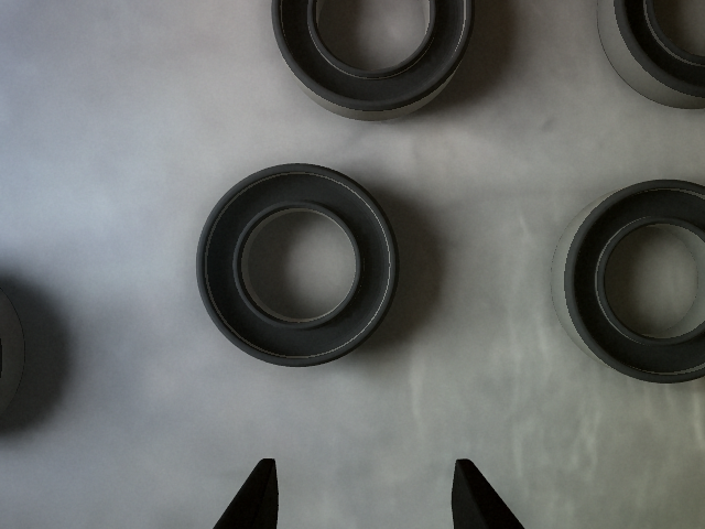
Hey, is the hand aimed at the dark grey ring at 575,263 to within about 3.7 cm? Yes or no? No
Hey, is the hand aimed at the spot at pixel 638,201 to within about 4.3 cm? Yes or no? No
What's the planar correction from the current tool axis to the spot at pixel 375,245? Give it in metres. Right: 0.005 m, up: 0.011 m
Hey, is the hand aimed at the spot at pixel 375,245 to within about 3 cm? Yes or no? Yes
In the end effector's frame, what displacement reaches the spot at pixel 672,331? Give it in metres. Right: 0.119 m, down: 0.020 m, forward: 0.084 m
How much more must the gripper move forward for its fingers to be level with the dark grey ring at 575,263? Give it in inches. 3.4 in
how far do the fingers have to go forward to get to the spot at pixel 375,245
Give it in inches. 3.7 in
